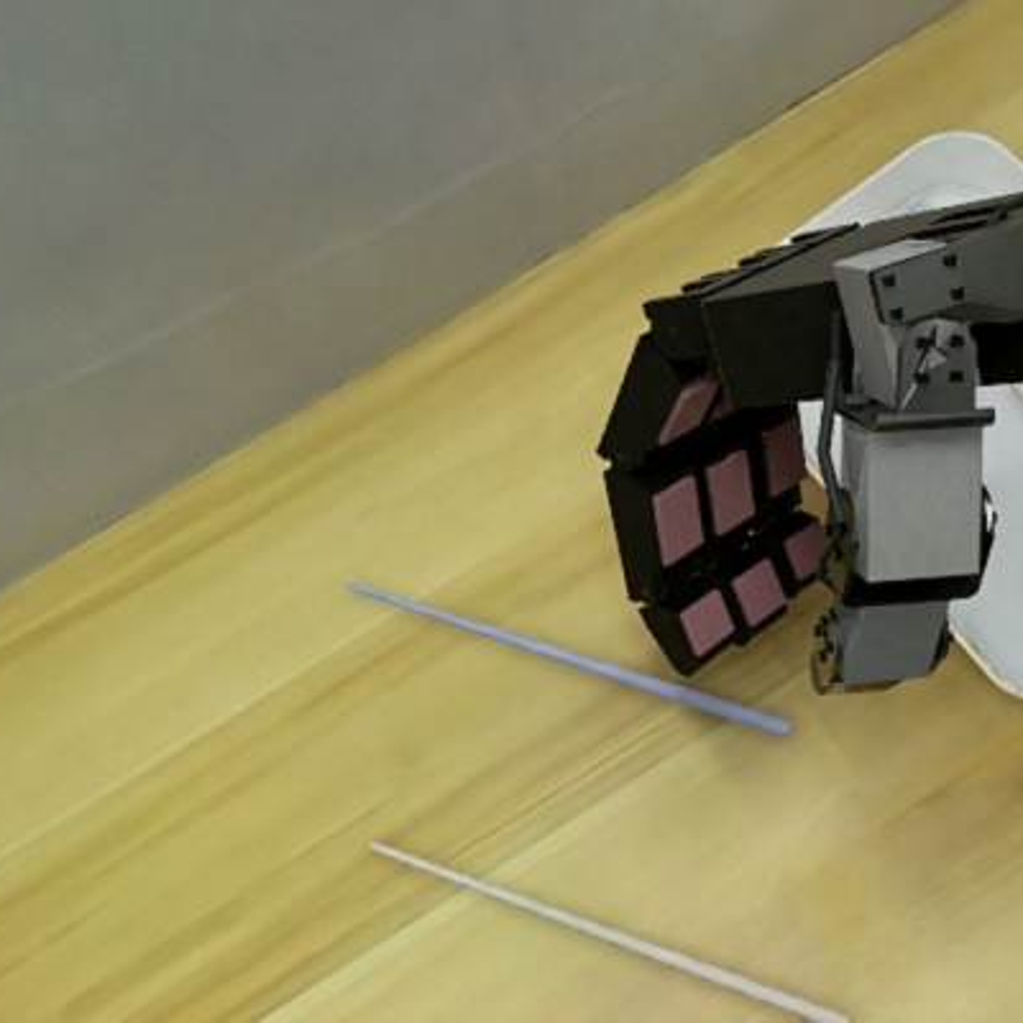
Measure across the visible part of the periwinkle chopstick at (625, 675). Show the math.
Actual span: about 24.8 cm
Edge pixels: (348, 582), (789, 730)
Span in pixels = sqrt((789 - 348)^2 + (730 - 582)^2) = 465 px
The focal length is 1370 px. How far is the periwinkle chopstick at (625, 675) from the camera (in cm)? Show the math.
Depth = focal length * actual span / span in pixels = 1370 * 24.8 / 465 = 73.1 cm
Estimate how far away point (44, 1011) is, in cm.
69.2
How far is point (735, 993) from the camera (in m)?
0.656
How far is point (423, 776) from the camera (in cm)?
70.8
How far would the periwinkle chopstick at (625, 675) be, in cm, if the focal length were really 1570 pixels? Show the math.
Depth = focal length * actual span / span in pixels = 1570 * 24.8 / 465 = 83.7 cm
